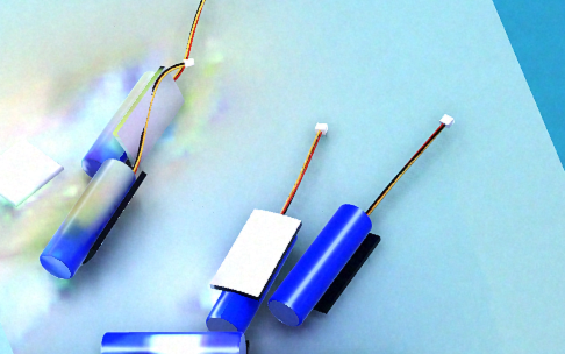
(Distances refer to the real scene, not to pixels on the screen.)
distance from point (244, 287) to point (22, 148) is roughly 17.9 cm
The actual distance between point (229, 290) and point (109, 333) is close to 6.1 cm.
The z-distance from the camera to point (244, 287) is 90.2 cm.
Along the camera's viewing axis, point (22, 148) is 101.3 cm out.
Point (109, 333) has a depth from the camera of 89.9 cm.
